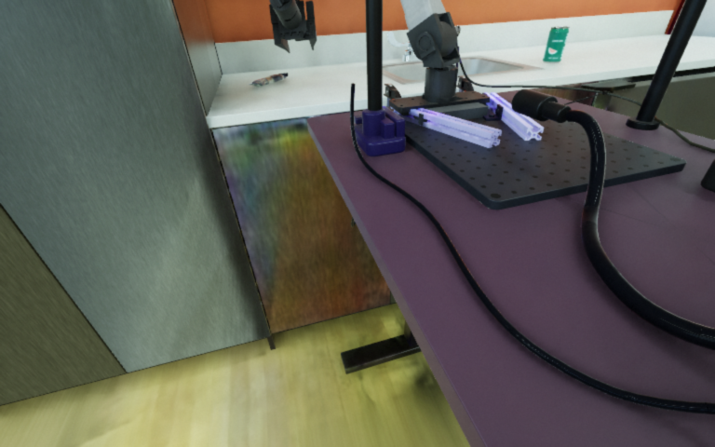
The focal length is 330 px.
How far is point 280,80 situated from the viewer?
105.4cm

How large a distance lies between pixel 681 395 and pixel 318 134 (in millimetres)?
604

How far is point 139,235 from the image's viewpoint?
2.732ft

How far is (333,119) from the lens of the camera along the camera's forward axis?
2.426 feet

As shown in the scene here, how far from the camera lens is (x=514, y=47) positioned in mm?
1484

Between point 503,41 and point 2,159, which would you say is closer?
point 2,159

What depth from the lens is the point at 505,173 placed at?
1.450 ft

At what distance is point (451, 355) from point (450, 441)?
91.1 cm

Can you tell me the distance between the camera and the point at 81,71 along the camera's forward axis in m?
0.631

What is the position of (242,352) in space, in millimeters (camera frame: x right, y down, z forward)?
(-428, 479, 1223)

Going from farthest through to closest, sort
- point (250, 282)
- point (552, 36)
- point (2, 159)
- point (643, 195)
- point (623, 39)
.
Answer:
point (623, 39), point (552, 36), point (250, 282), point (2, 159), point (643, 195)

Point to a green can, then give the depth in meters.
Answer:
[553, 39], 1.074 meters

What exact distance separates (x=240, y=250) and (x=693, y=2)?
1028mm

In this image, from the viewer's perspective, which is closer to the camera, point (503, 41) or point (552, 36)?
point (552, 36)

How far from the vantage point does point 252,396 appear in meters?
1.083

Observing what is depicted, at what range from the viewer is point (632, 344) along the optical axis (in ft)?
0.772

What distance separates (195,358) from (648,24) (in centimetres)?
253.8

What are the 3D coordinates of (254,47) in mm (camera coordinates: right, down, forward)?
(-378, -649, 1210)
